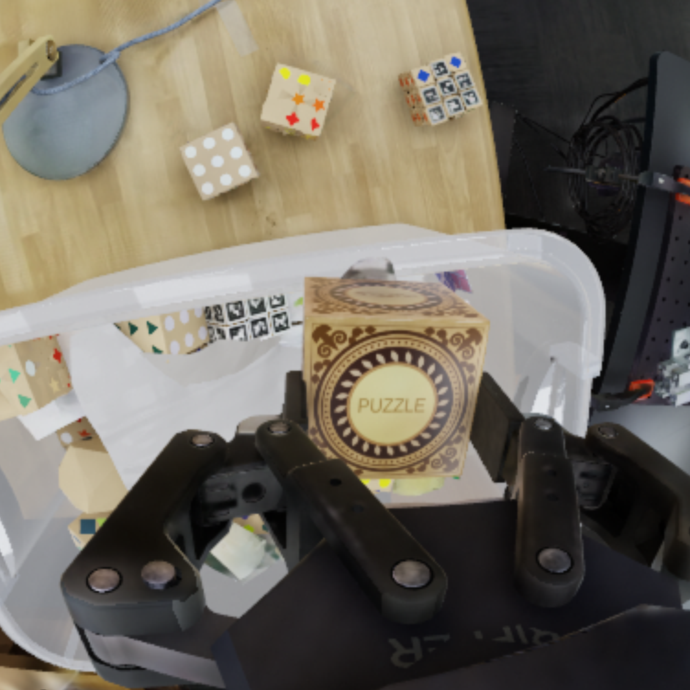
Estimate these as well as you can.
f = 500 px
* **the puzzle box at pixel 377,369 range from camera:** 15 centimeters
* **measured depth of the spot at 252,527:** 45 centimeters
* **Euclidean distance the spot at 252,527 to the wooden cube at pixel 300,96:** 40 centimeters
* **farther from lens, the spot at 305,588 or the spot at 162,70:** The spot at 162,70
* **Distance (the desk lamp at pixel 72,98, the puzzle box at pixel 377,369):** 46 centimeters
* **farthest of the wooden cube at pixel 300,96 and the spot at 373,166:** The spot at 373,166
* **the spot at 597,597 to the spot at 162,70 straight line:** 53 centimeters
